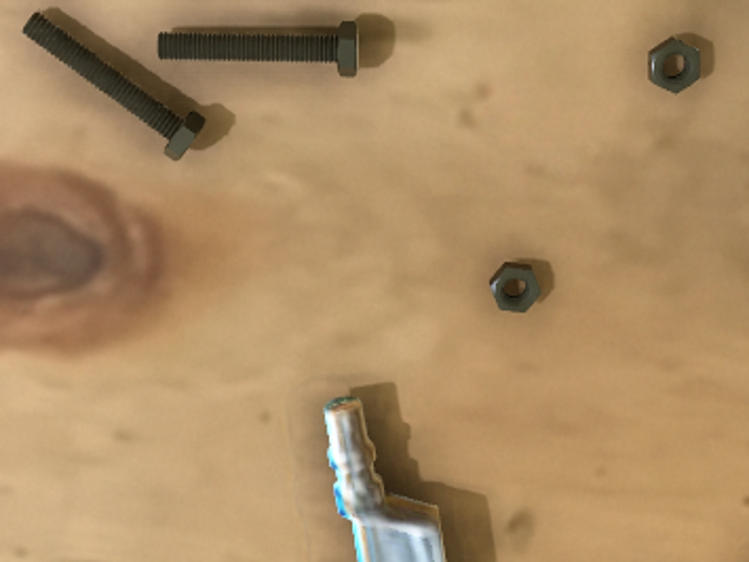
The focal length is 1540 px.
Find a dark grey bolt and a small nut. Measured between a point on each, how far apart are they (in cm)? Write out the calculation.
Dark grey bolt: at (201, 43), depth ≈ 31.4 cm
Small nut: at (507, 275), depth ≈ 33.4 cm
Difference across the image ≈ 7.9 cm
Depth difference = 33.4 - 31.4 = 2.0 cm
Distance = sqrt(difference across the image^2 + depth difference^2) = sqrt(7.9^2 + 2.0^2) = 8.1 cm
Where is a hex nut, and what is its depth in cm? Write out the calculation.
Pixel: (655, 62)
Edges: (647, 54), (700, 76)
Size in pixels = sqrt((700 - 647)^2 + (76 - 54)^2) = 57 px
Physical size ≈ 1.2 cm
Depth = focal length * physical size / size in pixels = 1540 * 1.2 / 57 = 32.4 cm
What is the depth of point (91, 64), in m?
0.32
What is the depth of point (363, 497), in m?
0.34
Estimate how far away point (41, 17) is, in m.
0.31
